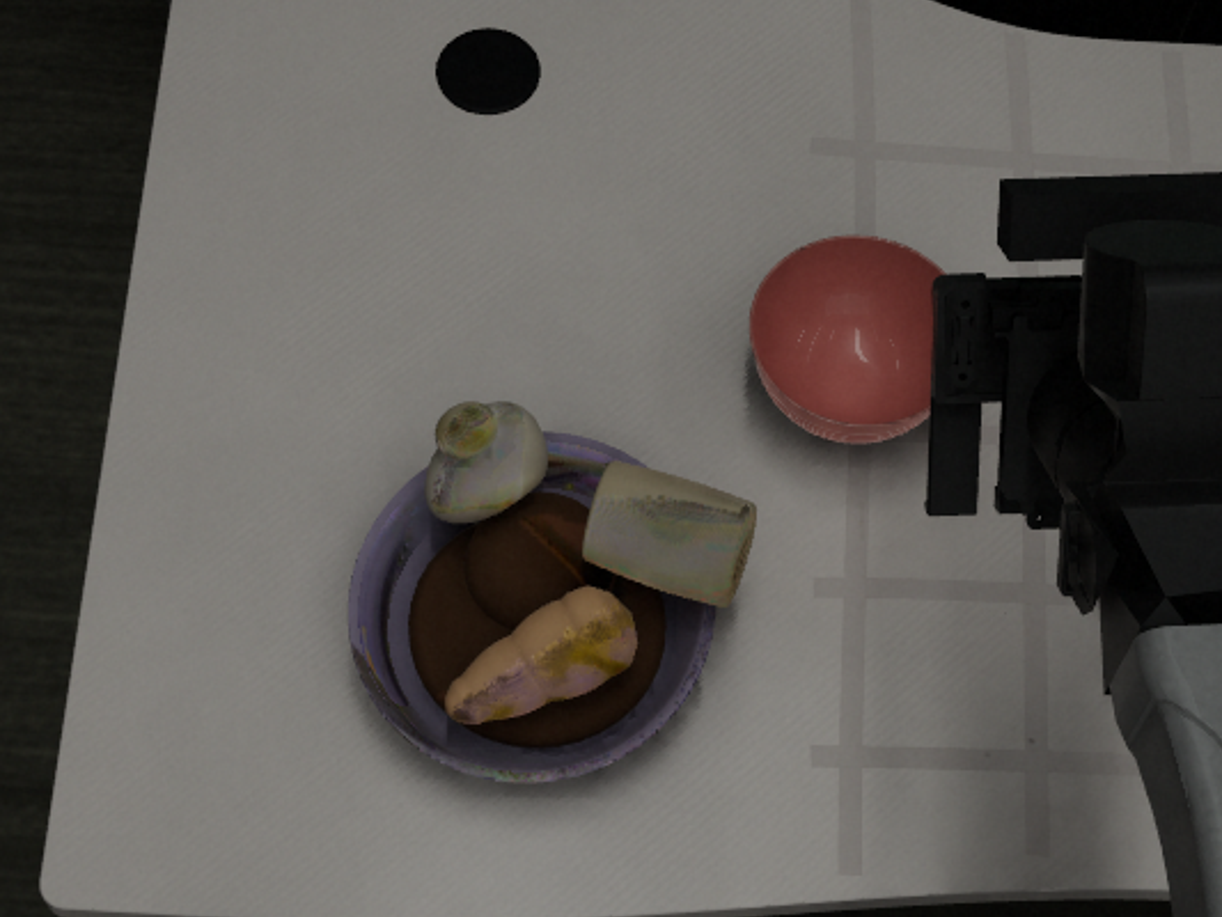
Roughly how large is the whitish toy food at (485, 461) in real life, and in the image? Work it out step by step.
Real size ~ 6.0 cm
Edges: (431, 461), (547, 461)
Size in pixels = 547 - 431 = 116 px
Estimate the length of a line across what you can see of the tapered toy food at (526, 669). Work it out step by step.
Real size ~ 10.2 cm
Edges: (447, 712), (630, 614)
Size in pixels = sqrt((630 - 447)**2 + (712 - 614)**2) = 208 px
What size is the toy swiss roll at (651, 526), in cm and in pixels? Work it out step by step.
Real size ~ 8.2 cm
Edges: (590, 506), (747, 558)
Size in pixels = sqrt((747 - 590)**2 + (558 - 506)**2) = 165 px
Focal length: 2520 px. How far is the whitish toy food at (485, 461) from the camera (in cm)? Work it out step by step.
Depth = focal length * real size / size in pixels = 2520 * 6.0 / 116 = 130.3 cm
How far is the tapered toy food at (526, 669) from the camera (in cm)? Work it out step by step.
Depth = focal length * real size / size in pixels = 2520 * 10.2 / 208 = 123.6 cm
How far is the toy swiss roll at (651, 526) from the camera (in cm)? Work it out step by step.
Depth = focal length * real size / size in pixels = 2520 * 8.2 / 165 = 125.2 cm
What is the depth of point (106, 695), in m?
1.286
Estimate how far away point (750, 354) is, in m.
1.374
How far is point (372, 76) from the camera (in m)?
1.447
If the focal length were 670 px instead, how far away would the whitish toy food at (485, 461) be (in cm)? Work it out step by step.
Depth = focal length * real size / size in pixels = 670 * 6.0 / 116 = 34.7 cm
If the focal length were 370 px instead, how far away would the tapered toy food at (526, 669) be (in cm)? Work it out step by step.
Depth = focal length * real size / size in pixels = 370 * 10.2 / 208 = 18.1 cm
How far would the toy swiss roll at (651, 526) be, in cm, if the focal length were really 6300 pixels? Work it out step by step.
Depth = focal length * real size / size in pixels = 6300 * 8.2 / 165 = 313.1 cm
